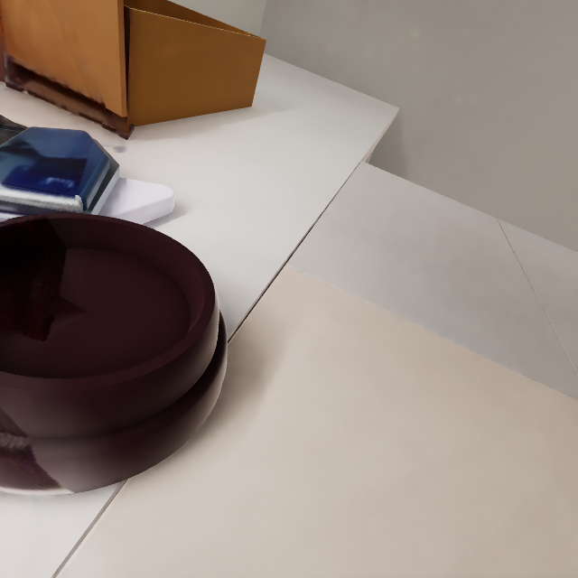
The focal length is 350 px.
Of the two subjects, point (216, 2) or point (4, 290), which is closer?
point (4, 290)

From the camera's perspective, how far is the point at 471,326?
0.195 meters

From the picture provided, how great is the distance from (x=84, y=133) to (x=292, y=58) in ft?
3.748

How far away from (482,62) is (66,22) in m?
1.115

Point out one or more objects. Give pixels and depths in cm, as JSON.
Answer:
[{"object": "dark blue angular box", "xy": [26, 166], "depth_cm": 13.9}, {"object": "white flat slab", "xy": [125, 198], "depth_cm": 16.7}]

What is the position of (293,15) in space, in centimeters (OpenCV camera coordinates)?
(1.2, -82.6, 105.3)

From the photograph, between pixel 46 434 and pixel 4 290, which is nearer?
pixel 46 434

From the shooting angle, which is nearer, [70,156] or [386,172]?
[70,156]

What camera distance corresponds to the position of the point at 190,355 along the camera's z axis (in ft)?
0.285

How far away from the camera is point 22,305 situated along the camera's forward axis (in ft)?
0.308

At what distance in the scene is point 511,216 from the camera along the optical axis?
1137mm

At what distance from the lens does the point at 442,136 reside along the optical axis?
1088mm

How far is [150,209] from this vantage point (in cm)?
17.2

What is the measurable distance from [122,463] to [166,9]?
0.530 meters

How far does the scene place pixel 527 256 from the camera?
0.322 metres

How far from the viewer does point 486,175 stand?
1.103 meters

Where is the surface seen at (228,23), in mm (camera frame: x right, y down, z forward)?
(-160, -707, 925)
